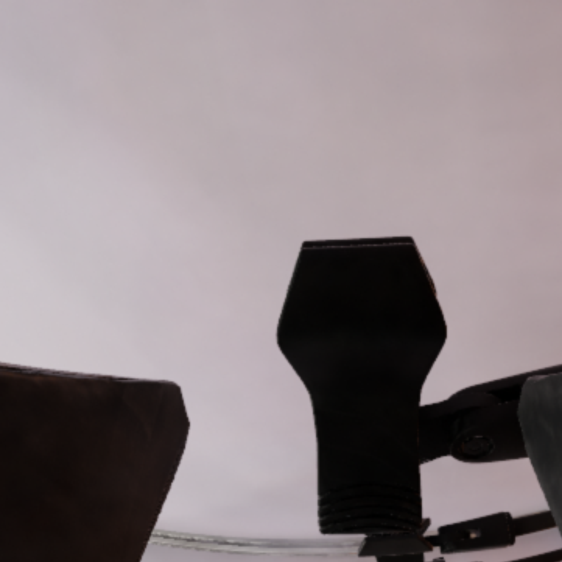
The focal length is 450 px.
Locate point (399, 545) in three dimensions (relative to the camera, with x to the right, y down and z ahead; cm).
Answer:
(4.8, 12.4, 18.1)

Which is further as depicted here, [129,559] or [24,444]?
[129,559]

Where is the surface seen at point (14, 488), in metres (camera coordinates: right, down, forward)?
(-0.031, 0.025, 0.043)

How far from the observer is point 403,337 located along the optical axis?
0.299 feet

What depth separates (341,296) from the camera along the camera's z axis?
0.301 feet

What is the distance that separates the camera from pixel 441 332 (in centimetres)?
8.9

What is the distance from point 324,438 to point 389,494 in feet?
0.072

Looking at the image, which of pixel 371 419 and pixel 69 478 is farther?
pixel 371 419

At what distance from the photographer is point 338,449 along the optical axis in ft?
0.348

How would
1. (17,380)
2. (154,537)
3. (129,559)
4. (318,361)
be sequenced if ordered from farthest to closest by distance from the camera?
(154,537) → (318,361) → (129,559) → (17,380)

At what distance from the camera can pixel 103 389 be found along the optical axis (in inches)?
2.52

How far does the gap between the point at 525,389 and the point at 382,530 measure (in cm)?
5.1

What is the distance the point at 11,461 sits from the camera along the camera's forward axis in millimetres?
43

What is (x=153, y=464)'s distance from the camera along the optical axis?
7.9cm

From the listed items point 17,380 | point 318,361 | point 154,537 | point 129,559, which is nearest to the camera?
point 17,380

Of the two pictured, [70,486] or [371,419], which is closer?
[70,486]

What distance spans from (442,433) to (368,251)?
59mm

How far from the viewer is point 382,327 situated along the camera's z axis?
0.091m

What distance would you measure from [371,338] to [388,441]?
1.20 inches

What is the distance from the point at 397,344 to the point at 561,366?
5.5 cm

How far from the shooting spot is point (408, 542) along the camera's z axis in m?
0.178

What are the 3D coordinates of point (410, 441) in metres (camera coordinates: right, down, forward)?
(0.030, 0.040, 0.103)

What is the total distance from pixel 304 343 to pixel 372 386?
0.022m
